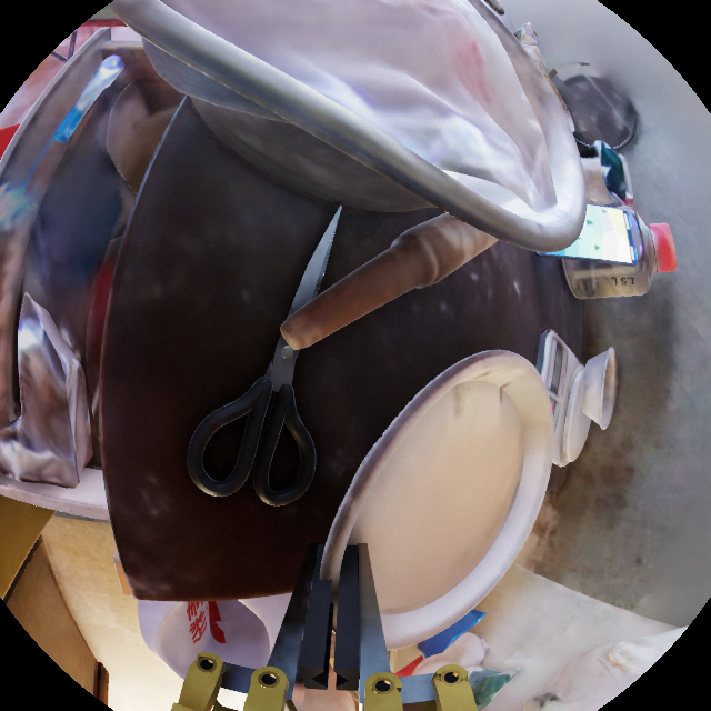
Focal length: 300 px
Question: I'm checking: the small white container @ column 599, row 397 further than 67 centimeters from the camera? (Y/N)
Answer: N.

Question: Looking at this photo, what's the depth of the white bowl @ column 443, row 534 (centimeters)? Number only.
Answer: 15.7

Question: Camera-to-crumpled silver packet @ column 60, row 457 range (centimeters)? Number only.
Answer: 13.6

